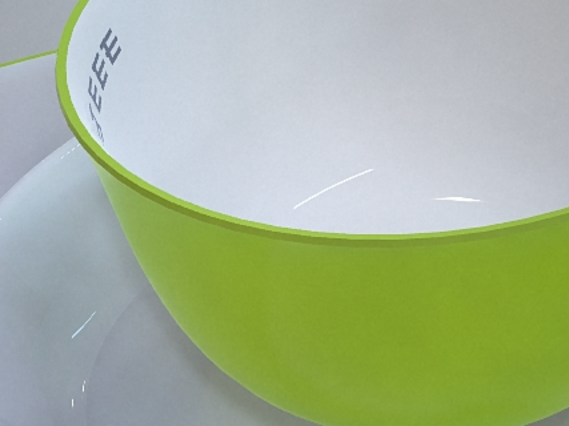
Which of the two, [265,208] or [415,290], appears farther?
[265,208]

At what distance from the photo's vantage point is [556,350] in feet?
0.677

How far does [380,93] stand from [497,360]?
3.83 inches

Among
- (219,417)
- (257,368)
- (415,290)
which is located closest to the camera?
(415,290)

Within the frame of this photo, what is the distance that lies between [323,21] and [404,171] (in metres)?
0.034

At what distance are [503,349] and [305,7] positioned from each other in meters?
0.101

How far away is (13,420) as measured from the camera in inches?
9.73

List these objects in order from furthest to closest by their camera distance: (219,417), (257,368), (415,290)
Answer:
(219,417), (257,368), (415,290)

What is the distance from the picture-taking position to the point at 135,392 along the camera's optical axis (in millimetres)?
263

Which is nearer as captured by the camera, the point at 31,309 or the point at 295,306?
the point at 295,306

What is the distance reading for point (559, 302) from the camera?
19.8 cm

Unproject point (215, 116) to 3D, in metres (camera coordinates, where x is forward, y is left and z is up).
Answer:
(0.275, 0.013, 0.018)

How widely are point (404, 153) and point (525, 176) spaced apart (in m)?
0.025

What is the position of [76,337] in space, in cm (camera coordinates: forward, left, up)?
(27.3, 3.9, -2.3)

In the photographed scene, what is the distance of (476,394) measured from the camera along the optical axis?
0.691 ft

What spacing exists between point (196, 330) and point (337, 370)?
0.027 meters

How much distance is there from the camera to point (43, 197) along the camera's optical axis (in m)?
0.279

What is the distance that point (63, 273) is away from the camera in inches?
10.94

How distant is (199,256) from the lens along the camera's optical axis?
0.668ft

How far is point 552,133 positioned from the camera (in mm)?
281

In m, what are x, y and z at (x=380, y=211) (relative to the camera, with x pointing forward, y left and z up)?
(0.283, -0.019, 0.000)

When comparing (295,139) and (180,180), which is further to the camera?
(295,139)

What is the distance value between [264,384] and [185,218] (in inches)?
1.50
